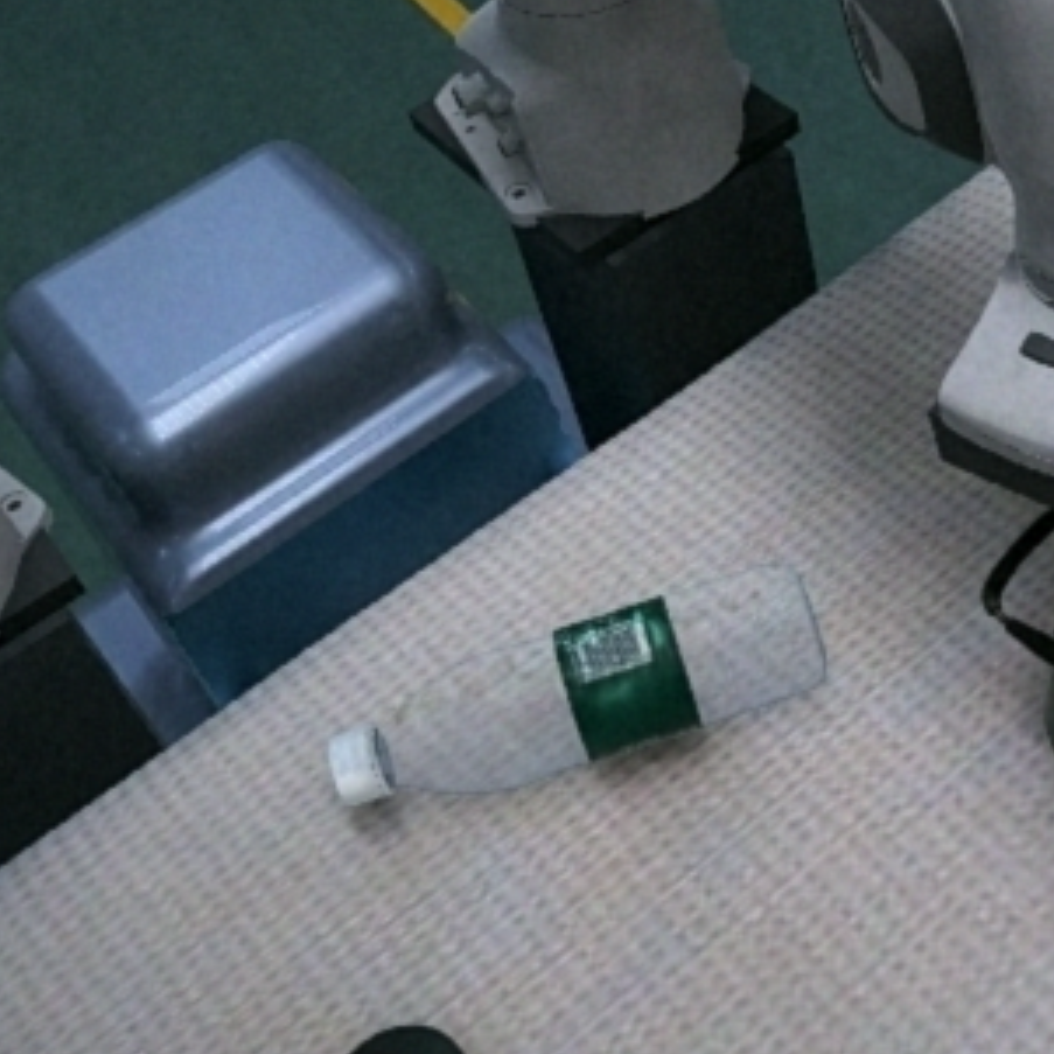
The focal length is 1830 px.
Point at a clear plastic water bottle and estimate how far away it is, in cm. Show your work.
Position in the image: (597, 677)
Opposite edges: (575, 623), (618, 755)
Apparent size = √((618 - 575)² + (755 - 623)²) = 139 px
Real size ≈ 6.2 cm
Distance from the camera = focal length · real size / apparent size = 1830 · 6.2 / 139 = 81.6 cm
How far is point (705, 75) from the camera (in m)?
1.097
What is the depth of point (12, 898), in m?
0.853
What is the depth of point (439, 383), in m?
1.111
